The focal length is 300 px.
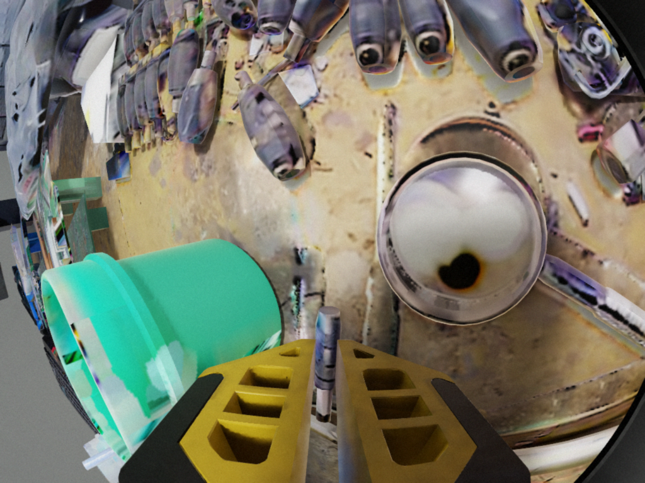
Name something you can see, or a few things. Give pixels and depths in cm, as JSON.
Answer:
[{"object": "slim cylinder", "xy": [327, 327], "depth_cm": 8.8}, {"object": "magnifying glass", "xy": [479, 254], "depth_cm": 6.4}]

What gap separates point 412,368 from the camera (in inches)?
2.72

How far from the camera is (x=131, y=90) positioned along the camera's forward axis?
0.117 m

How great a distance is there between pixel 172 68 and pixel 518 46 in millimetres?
116

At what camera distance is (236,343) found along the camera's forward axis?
0.083 metres

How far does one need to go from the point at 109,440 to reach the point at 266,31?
0.145m

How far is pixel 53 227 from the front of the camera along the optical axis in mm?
113

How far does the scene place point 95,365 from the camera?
45 millimetres

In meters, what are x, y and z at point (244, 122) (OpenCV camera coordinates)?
(-0.023, -0.035, 0.083)

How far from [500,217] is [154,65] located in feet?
0.482

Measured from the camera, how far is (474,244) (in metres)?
0.064

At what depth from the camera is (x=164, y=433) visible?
3.9 centimetres

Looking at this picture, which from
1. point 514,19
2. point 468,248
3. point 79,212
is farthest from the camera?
point 79,212

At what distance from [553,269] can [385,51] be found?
64mm

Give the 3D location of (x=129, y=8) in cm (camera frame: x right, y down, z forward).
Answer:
(-11.4, -13.8, 11.4)

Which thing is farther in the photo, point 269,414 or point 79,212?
point 79,212

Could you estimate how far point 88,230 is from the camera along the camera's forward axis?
0.149 metres

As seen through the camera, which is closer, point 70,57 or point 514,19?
point 514,19
